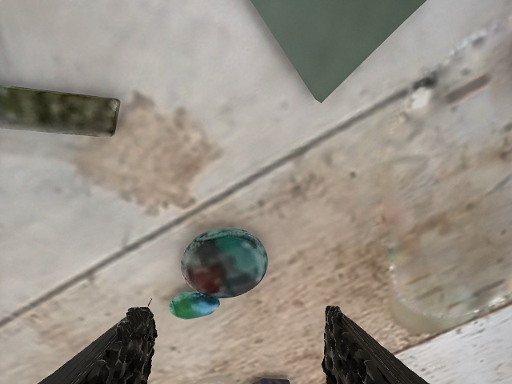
**Question:** How far past the fingertips, in the pointing direction, is the dark multicolour oval stone at x=223, y=256 (mm)? Digits only.
**Answer:** 18

**Question:** How far past the fingertips, in the pointing direction, is the green rectangular stone at x=16, y=114 (mm)? Digits only.
**Answer:** 16

**Question:** How far past the fingertips, in the pointing direction, is the small green blue stone at x=190, y=303 (mm)? Digits only.
**Answer:** 19

**Question:** How far past the fingertips, in the pointing direction, is the spot at x=170, y=307 (mm)? Digits only.
**Answer:** 20

**Question:** How far past the fingertips, in the pointing direction, is the spot at x=215, y=292 (mm)? Digits only.
**Answer:** 19

